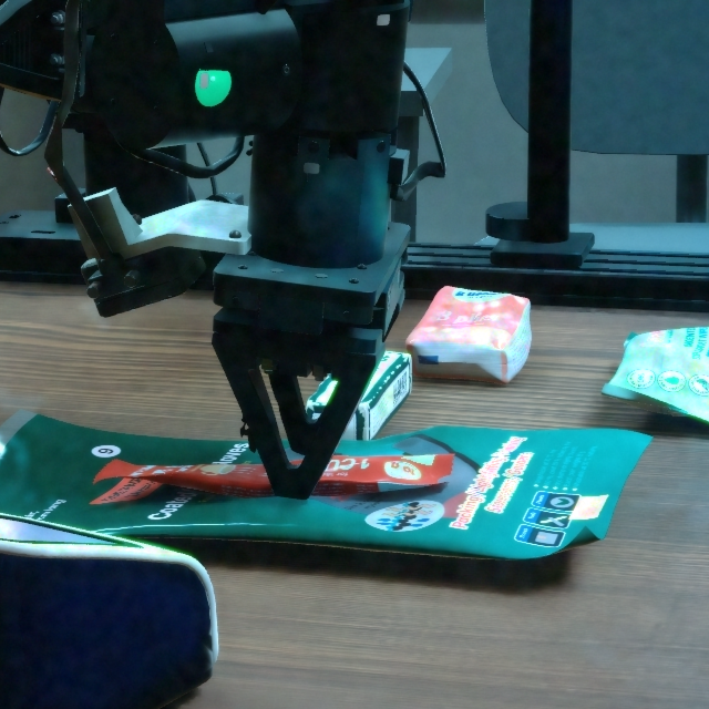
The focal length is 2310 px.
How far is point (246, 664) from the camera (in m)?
0.856
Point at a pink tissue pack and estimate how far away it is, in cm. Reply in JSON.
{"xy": [499, 352], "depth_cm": 116.5}
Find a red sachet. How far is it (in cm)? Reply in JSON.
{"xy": [374, 476], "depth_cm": 96.7}
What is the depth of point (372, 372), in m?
0.918
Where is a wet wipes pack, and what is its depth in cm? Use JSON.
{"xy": [651, 365], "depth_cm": 110.8}
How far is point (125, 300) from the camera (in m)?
0.963
